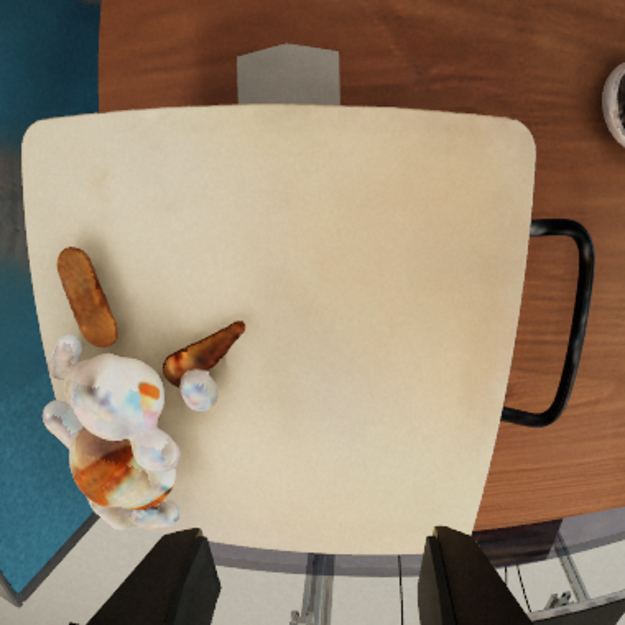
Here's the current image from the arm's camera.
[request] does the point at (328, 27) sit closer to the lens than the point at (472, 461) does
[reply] no
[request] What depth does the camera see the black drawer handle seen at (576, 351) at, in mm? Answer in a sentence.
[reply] Looking through the camera, the black drawer handle seen at (576, 351) is about 181 mm away.
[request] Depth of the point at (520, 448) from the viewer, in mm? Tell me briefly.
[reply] The point at (520, 448) sits 254 mm from the camera.
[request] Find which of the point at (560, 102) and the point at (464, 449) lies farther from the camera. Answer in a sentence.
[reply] Between the point at (560, 102) and the point at (464, 449), the greater distance from the camera belongs to the point at (560, 102).
